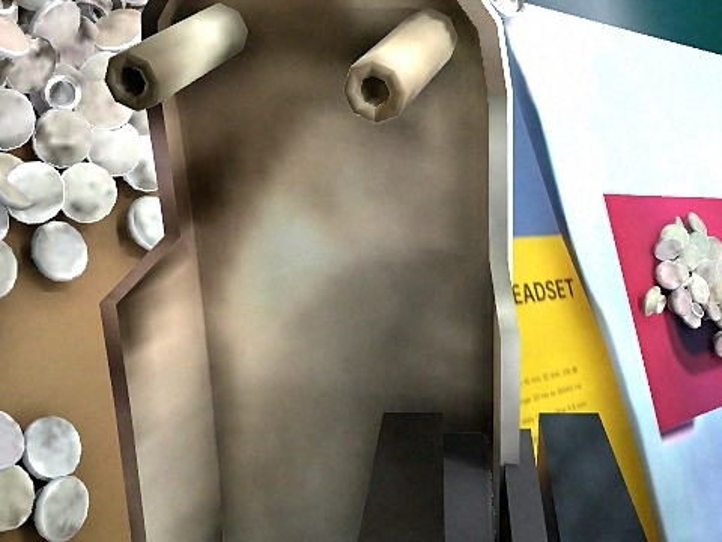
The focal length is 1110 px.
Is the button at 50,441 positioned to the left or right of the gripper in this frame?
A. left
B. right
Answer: A.
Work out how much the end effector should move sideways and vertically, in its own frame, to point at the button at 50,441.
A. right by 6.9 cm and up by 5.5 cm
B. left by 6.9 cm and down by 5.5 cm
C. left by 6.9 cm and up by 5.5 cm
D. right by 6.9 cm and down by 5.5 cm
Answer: B.
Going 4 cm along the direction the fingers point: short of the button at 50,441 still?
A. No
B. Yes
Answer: B.
